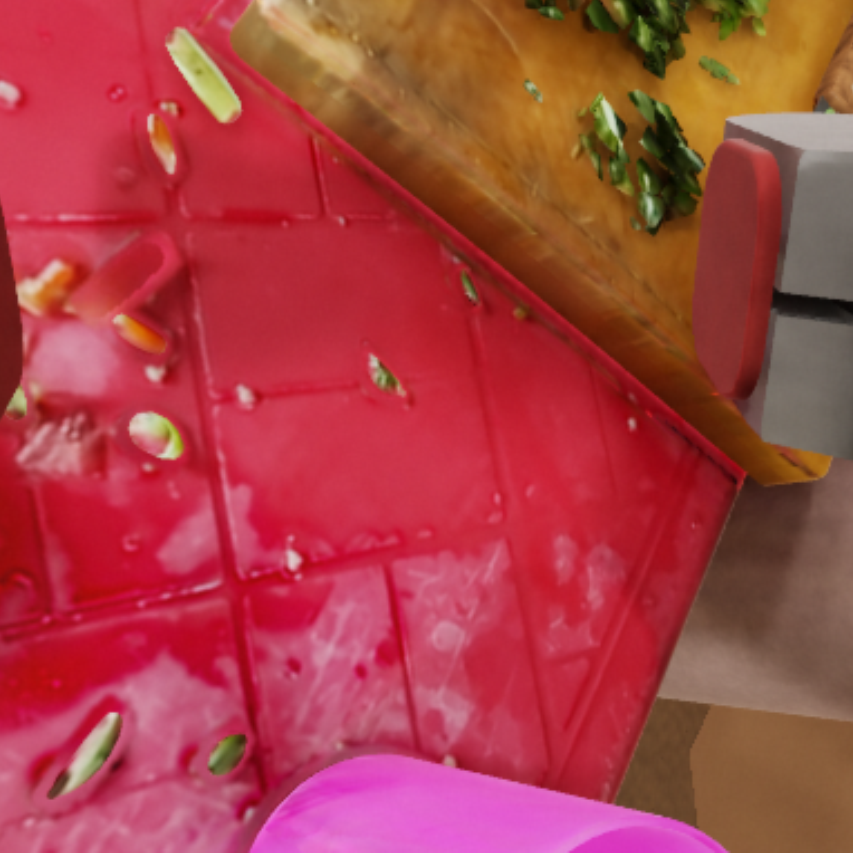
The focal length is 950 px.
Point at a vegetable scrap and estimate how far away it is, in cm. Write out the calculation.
Position in the image: (231, 749)
Opposite edges: (210, 772), (245, 737)
Size in pixels = √((245 - 210)² + (772 - 737)²) = 49 px
Real size ≈ 1.2 cm
Distance from the camera = focal length · real size / size in pixels = 950 · 1.2 / 49 = 23.3 cm
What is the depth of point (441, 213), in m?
0.305
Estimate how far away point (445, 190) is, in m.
0.295
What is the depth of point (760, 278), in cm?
11.0
